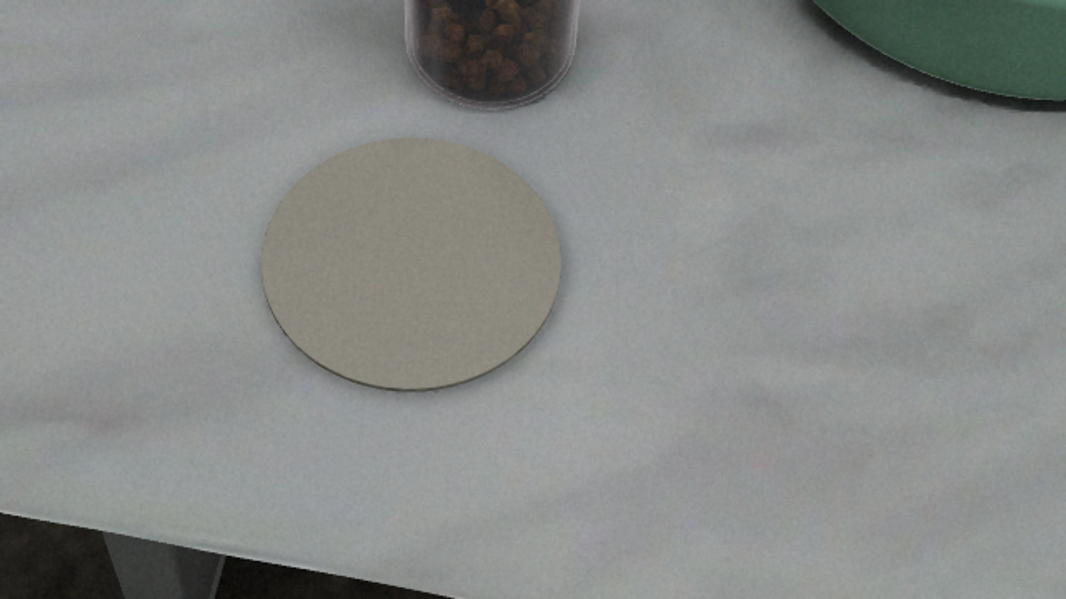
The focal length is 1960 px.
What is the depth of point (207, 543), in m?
0.755
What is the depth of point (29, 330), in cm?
80.1
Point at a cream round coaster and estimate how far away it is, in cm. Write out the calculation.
Pixel: (410, 225)
Edges: (261, 265), (561, 265)
Size in the image = 561 - 261 = 300 px
Actual size ~ 12.5 cm
Distance from the camera = focal length * actual size / size in the image = 1960 * 12.5 / 300 = 81.7 cm
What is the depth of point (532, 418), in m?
0.789
